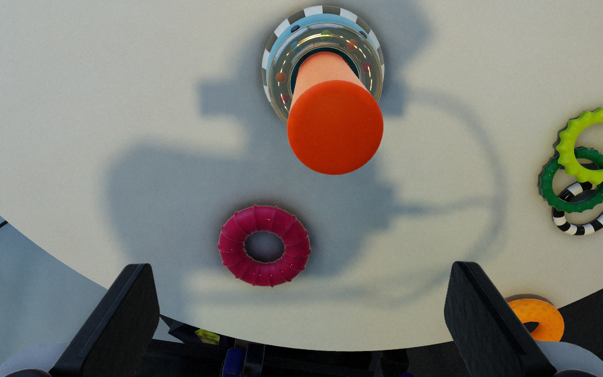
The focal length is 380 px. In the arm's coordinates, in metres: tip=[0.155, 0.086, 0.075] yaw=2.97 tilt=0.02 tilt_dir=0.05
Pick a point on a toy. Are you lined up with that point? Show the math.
Toy: pixel (350, 115)
Where the gripper would land: (306, 127)
Gap right in the picture ≈ 0.018 m
Gap up in the picture ≈ 0.037 m
Picture right, in the arm's axes = (cos(yaw), sin(yaw)) = (cos(2.97), sin(2.97)) = (-0.985, 0.171)
Picture up, in the arm's axes = (-sin(yaw), cos(yaw)) = (-0.171, -0.985)
Move = gap right * picture right + gap up * picture up = 0.018 * (-0.985, 0.171) + 0.037 * (-0.171, -0.985) = (-0.024, -0.033) m
New position = tip + move = (0.155, 0.086) + (-0.024, -0.033) = (0.131, 0.053) m
Length of the move = sqrt((-0.024)^2 + (-0.033)^2) = 0.041 m
Lined up (within 0.02 m)? 0.041 >= 0.02, so no
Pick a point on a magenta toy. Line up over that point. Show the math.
Magenta toy: pixel (275, 274)
Where the gripper would land: (306, 127)
Gap right in the picture ≈ -0.032 m
Gap up in the picture ≈ -0.170 m
Picture right, in the arm's axes = (cos(yaw), sin(yaw)) = (cos(2.97), sin(2.97)) = (-0.985, 0.171)
Picture up, in the arm's axes = (-sin(yaw), cos(yaw)) = (-0.171, -0.985)
Move = gap right * picture right + gap up * picture up = -0.032 * (-0.985, 0.171) + (-0.170) * (-0.171, -0.985) = (0.061, 0.162) m
New position = tip + move = (0.155, 0.086) + (0.061, 0.162) = (0.216, 0.248) m
Length of the move = sqrt(0.061^2 + 0.162^2) = 0.173 m
Lined up before moving (within 0.02 m)? 0.173 >= 0.02, so no
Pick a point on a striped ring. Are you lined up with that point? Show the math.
Striped ring: pixel (597, 222)
Where the gripper would land: (306, 127)
Gap right in the picture ≈ 0.291 m
Gap up in the picture ≈ -0.113 m
Picture right, in the arm's axes = (cos(yaw), sin(yaw)) = (cos(2.97), sin(2.97)) = (-0.985, 0.171)
Picture up, in the arm's axes = (-sin(yaw), cos(yaw)) = (-0.171, -0.985)
Move = gap right * picture right + gap up * picture up = 0.291 * (-0.985, 0.171) + (-0.113) * (-0.171, -0.985) = (-0.267, 0.161) m
New position = tip + move = (0.155, 0.086) + (-0.267, 0.161) = (-0.112, 0.247) m
Length of the move = sqrt((-0.267)^2 + 0.161^2) = 0.312 m
Lined up (within 0.02 m)? 0.312 >= 0.02, so no
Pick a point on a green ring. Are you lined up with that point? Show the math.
Green ring: pixel (599, 199)
Where the gripper would land: (306, 127)
Gap right in the picture ≈ 0.273 m
Gap up in the picture ≈ -0.081 m
Picture right, in the arm's axes = (cos(yaw), sin(yaw)) = (cos(2.97), sin(2.97)) = (-0.985, 0.171)
Picture up, in the arm's axes = (-sin(yaw), cos(yaw)) = (-0.171, -0.985)
Move = gap right * picture right + gap up * picture up = 0.273 * (-0.985, 0.171) + (-0.081) * (-0.171, -0.985) = (-0.255, 0.126) m
New position = tip + move = (0.155, 0.086) + (-0.255, 0.126) = (-0.100, 0.212) m
Length of the move = sqrt((-0.255)^2 + 0.126^2) = 0.284 m
Lined up (within 0.02 m)? 0.284 >= 0.02, so no
